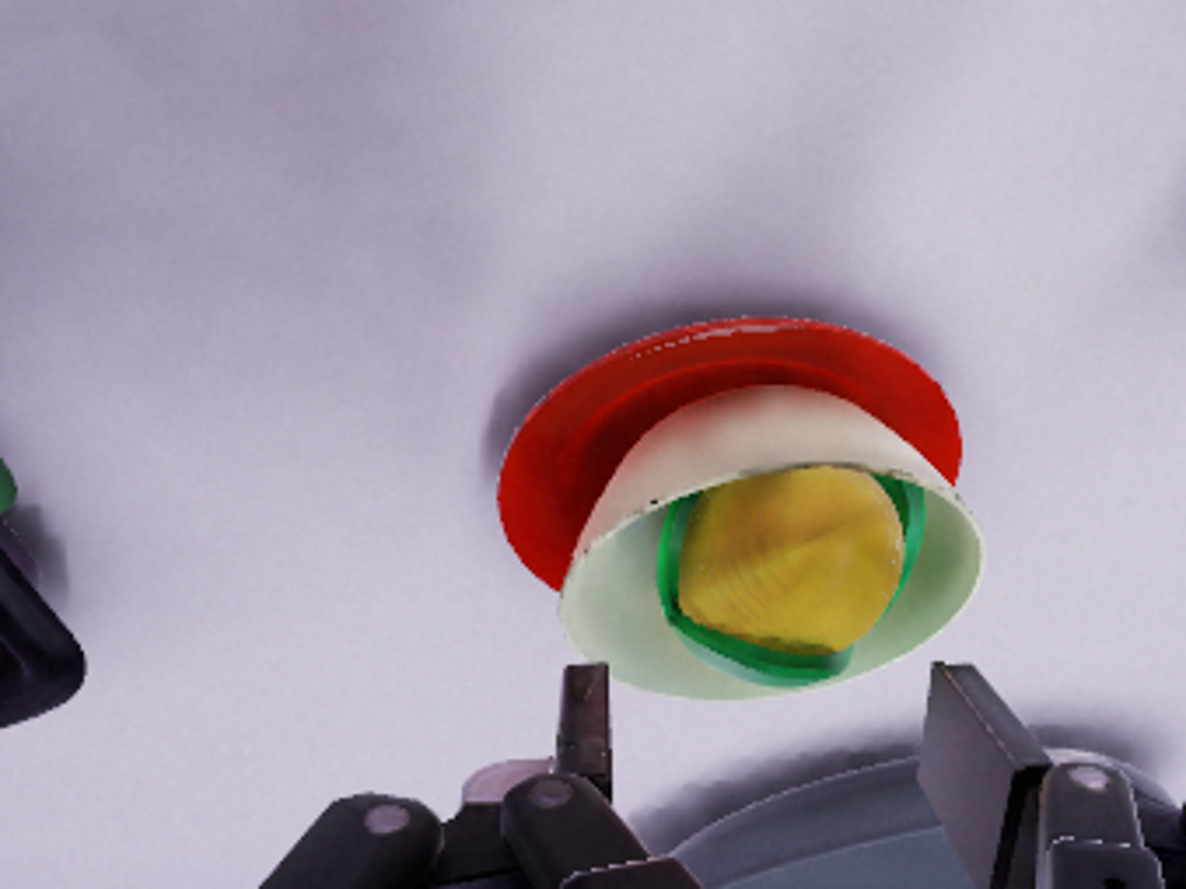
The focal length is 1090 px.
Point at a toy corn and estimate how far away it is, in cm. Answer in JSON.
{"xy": [785, 579], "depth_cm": 16.7}
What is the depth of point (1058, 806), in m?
0.12
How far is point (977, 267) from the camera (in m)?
0.19
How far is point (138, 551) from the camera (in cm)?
23.8
